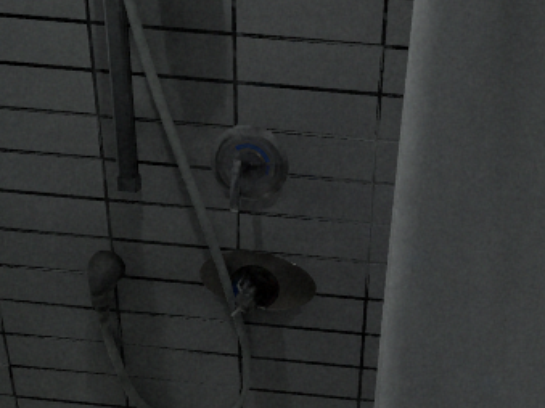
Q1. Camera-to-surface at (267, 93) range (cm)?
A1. 78.6cm

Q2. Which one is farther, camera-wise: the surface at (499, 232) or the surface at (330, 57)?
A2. the surface at (330, 57)

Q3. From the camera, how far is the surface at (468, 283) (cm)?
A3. 28.3cm

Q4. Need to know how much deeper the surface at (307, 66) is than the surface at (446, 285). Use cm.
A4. 46.4cm

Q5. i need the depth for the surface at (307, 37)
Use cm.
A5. 73.3cm

